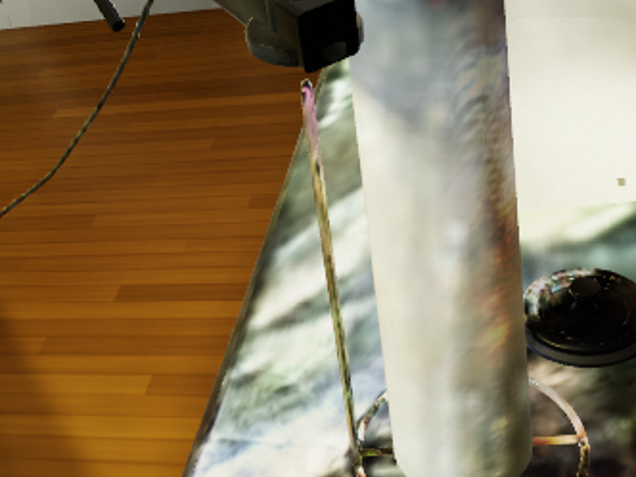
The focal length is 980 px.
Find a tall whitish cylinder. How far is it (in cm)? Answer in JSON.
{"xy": [412, 117], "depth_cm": 38.0}
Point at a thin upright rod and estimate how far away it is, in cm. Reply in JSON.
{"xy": [334, 295], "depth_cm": 47.1}
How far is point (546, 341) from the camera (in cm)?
58.2
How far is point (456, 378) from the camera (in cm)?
45.8
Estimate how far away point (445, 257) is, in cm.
41.7
